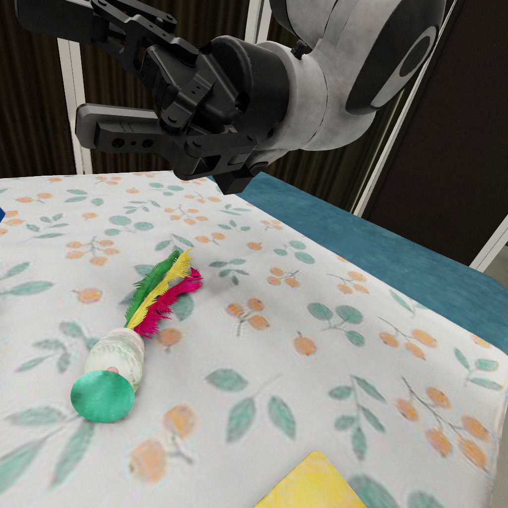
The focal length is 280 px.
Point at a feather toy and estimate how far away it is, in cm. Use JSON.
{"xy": [111, 357], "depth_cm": 19.3}
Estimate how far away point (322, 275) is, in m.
0.397
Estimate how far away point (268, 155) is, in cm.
27.3
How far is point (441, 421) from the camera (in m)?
0.236
